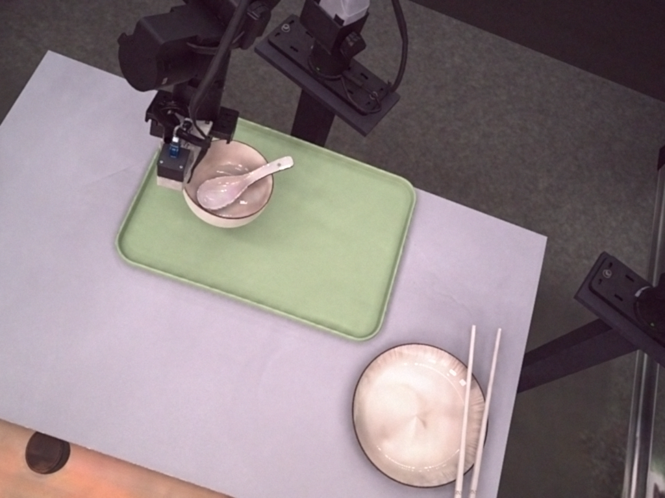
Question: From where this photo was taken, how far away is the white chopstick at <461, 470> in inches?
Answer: 33.0

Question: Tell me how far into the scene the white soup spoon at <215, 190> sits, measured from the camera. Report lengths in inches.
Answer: 35.2

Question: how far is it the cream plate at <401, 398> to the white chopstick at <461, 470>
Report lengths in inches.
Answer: 4.6

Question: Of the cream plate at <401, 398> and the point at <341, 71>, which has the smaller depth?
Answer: cream plate at <401, 398>

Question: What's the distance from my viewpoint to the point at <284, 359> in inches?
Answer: 34.9

